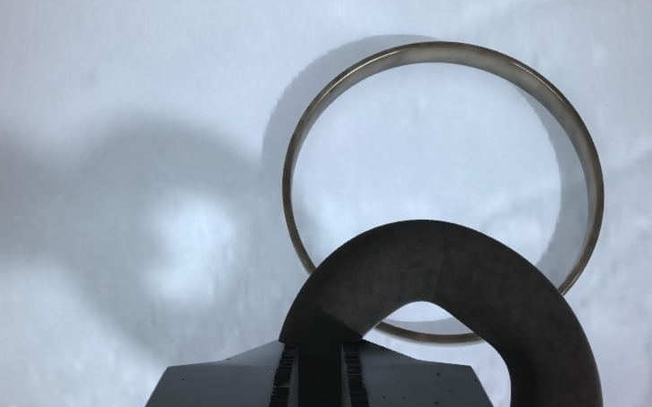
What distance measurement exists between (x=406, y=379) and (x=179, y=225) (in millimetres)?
94

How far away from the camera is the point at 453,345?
156 millimetres

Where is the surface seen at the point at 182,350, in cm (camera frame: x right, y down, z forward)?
(-2.8, 2.9, 16.0)

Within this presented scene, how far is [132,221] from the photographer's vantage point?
16.8 cm

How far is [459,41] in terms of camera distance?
0.597ft

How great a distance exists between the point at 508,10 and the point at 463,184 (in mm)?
46

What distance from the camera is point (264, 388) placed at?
0.080 m

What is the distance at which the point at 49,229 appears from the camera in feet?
0.552

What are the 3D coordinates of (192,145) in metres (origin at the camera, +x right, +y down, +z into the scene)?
(-0.029, -0.012, 0.174)

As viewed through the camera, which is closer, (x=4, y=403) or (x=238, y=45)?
(x=4, y=403)

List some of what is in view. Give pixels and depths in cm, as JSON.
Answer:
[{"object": "dark hair tie", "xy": [538, 361], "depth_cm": 11.0}, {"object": "bronze bangle", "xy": [530, 77], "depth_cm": 17.0}]

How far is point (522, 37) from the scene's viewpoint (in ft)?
0.598

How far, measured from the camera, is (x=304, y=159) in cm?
17.1

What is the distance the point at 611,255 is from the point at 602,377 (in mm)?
24

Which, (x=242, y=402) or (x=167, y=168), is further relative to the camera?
(x=167, y=168)

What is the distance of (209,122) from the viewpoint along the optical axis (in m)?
0.176

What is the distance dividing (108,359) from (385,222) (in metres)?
0.061

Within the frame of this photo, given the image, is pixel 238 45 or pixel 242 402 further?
pixel 238 45
